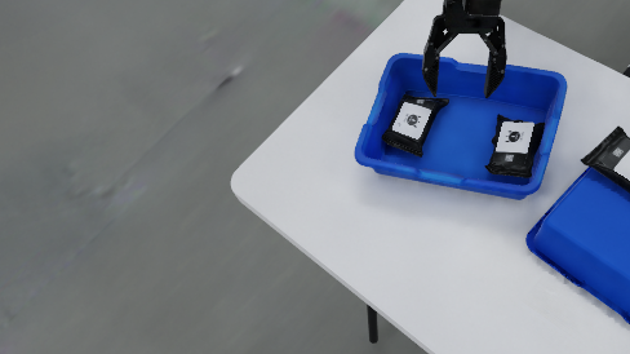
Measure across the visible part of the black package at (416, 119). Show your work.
Real size ≈ 7.1 cm
Endpoints: (396, 110), (431, 127)
Apparent size = √((431 − 396)² + (127 − 110)²) = 39 px
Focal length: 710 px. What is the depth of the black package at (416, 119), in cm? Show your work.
Distance from the camera = focal length × real size ÷ apparent size = 710 × 7.1 ÷ 39 = 129.3 cm
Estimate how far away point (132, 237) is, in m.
2.266
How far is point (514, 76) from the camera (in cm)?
122.8
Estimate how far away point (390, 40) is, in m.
1.398
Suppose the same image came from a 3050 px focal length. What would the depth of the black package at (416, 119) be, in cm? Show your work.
Distance from the camera = focal length × real size ÷ apparent size = 3050 × 7.1 ÷ 39 = 555.3 cm
